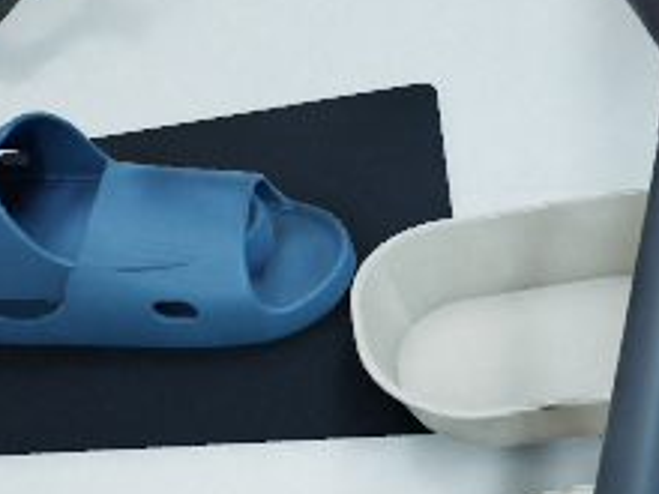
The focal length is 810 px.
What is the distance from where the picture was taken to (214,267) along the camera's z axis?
436 millimetres

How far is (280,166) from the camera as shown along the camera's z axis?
570 millimetres

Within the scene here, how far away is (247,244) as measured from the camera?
1.481 ft

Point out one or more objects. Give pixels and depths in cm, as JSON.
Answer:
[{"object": "blue slipper", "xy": [169, 273], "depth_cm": 43.6}]

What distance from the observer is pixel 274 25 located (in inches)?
28.70

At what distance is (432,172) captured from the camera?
21.06 inches

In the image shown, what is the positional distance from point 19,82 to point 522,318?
547 millimetres

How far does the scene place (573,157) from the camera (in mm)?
527

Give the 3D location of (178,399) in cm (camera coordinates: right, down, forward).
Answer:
(-8.5, 8.4, 43.4)

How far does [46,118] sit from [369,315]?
0.234 meters

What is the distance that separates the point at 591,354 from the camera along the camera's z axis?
41.0cm

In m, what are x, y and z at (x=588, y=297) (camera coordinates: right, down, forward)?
(0.128, 0.027, 0.435)

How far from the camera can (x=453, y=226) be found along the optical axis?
426mm
